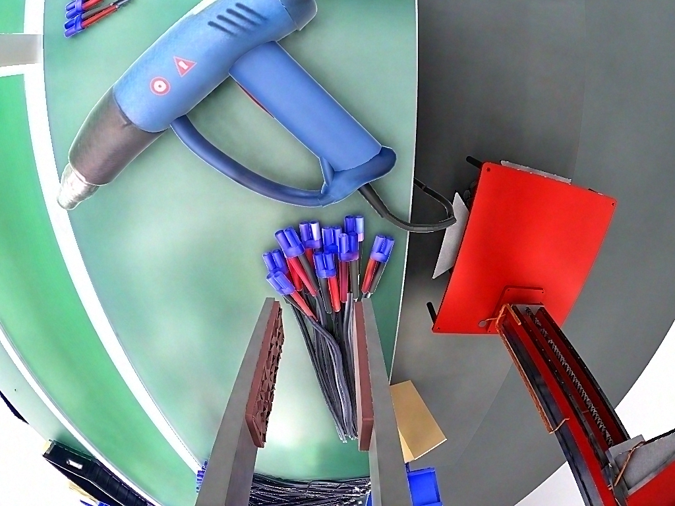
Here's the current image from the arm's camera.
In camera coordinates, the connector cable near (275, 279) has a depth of 28.5 cm.
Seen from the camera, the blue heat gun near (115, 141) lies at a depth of 17.5 cm.
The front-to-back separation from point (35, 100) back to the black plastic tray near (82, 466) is 39.3 cm.
